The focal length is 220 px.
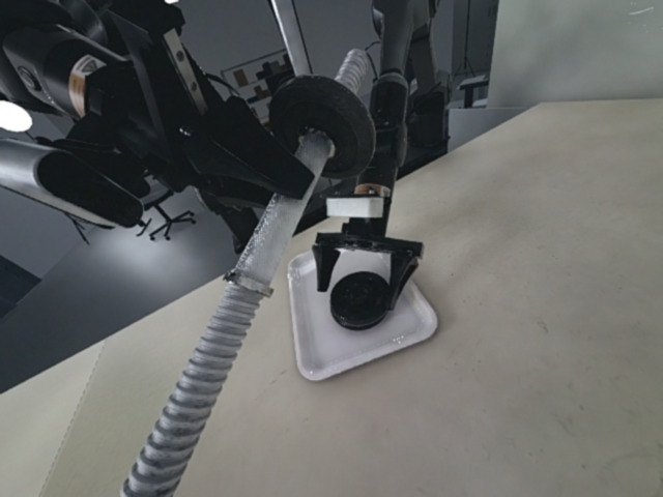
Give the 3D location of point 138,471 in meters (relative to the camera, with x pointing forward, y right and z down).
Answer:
(0.106, -0.093, 0.108)

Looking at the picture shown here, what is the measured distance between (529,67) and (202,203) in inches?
43.83

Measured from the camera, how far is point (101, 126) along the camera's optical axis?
5.42 inches

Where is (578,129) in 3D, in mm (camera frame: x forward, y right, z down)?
(563, 631, -303)

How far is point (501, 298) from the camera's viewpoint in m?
0.300

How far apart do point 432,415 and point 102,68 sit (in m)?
0.391

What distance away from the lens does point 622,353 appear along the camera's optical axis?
22.4cm

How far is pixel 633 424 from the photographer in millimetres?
188

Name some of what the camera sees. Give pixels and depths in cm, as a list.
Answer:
- silver dumbbell bar (191, 392): 11.6 cm
- black plate (336, 97): 14.8 cm

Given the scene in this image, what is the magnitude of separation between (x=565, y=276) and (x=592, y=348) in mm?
101

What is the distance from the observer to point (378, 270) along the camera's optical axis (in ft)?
1.299

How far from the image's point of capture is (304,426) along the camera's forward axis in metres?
0.256

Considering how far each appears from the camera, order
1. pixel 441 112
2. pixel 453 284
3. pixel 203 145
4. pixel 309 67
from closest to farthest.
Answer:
1. pixel 203 145
2. pixel 453 284
3. pixel 309 67
4. pixel 441 112

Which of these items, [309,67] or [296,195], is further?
[309,67]

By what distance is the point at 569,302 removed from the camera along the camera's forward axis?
0.272 meters

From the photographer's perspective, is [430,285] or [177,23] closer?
[177,23]

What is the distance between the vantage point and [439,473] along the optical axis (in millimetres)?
199

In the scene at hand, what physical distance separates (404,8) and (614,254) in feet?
1.487
